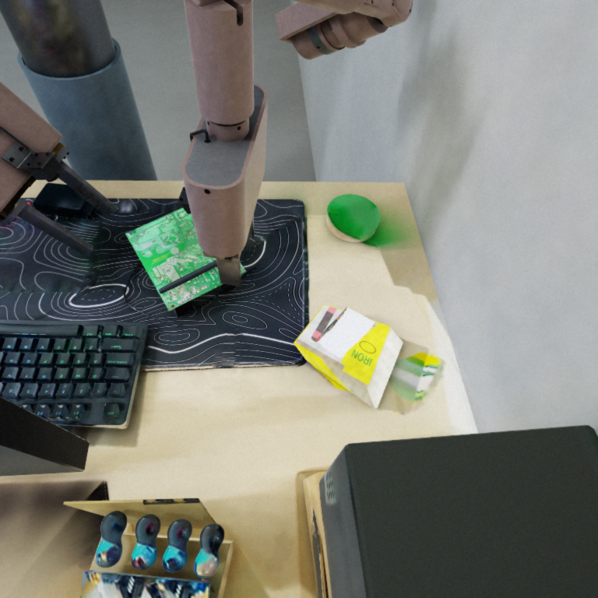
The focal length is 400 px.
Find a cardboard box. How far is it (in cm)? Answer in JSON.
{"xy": [117, 564], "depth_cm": 32.5}
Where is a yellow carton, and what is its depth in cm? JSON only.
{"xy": [335, 350], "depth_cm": 50.0}
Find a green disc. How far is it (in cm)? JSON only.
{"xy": [342, 221], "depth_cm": 64.6}
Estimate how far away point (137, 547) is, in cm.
29.9
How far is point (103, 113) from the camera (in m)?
0.77
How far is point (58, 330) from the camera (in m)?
0.50
